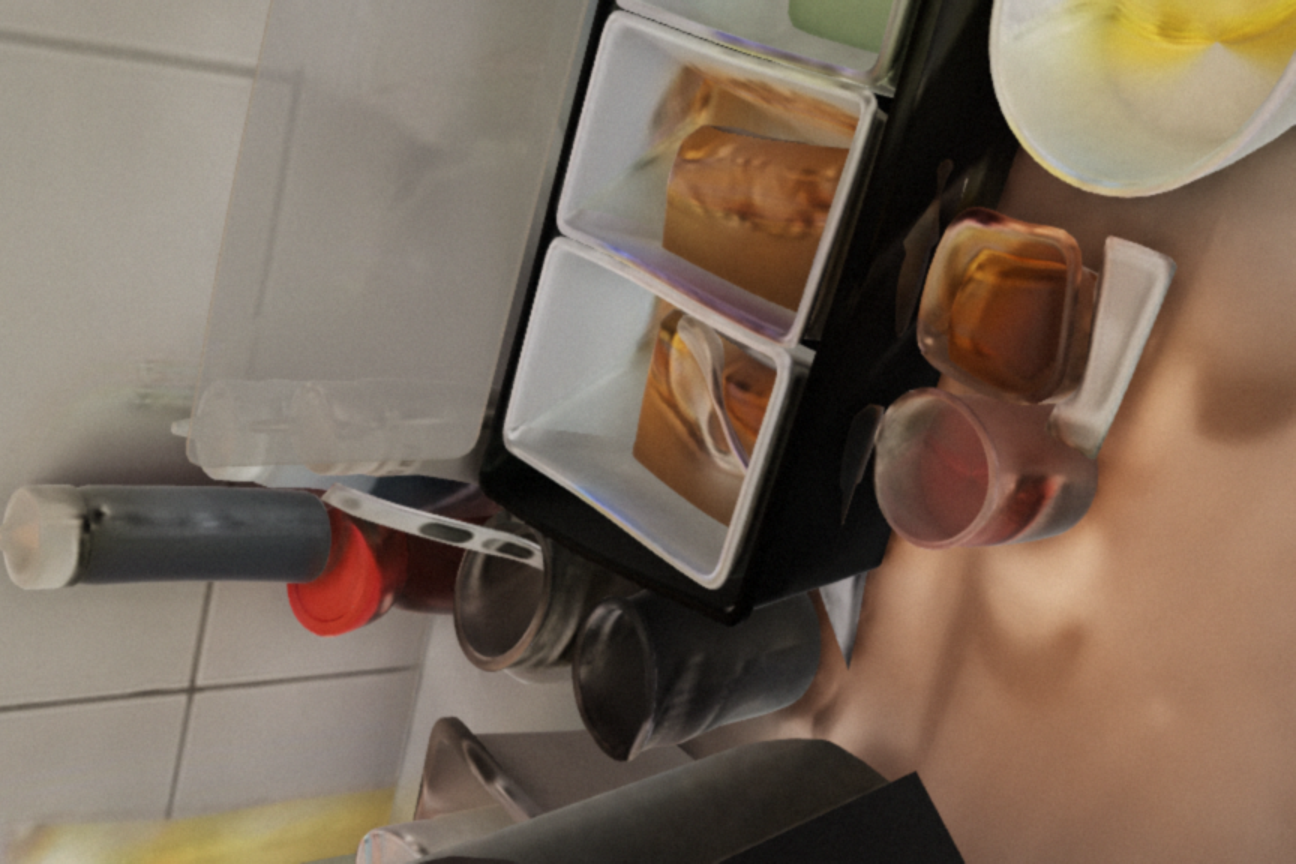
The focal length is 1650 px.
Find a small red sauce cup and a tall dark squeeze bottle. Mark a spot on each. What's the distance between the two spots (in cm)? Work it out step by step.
Small red sauce cup: at (981, 486), depth ≈ 55.6 cm
Tall dark squeeze bottle: at (63, 552), depth ≈ 68.7 cm
Difference across the image ≈ 34.8 cm
Depth difference = 68.7 − 55.6 = 13.1 cm
Straight-line distance = √(difference across the image² + depth difference²) = √(34.8² + 13.1²) = 37.2 cm
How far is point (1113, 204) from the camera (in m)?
0.559
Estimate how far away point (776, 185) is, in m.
0.588
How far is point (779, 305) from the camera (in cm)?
60.4
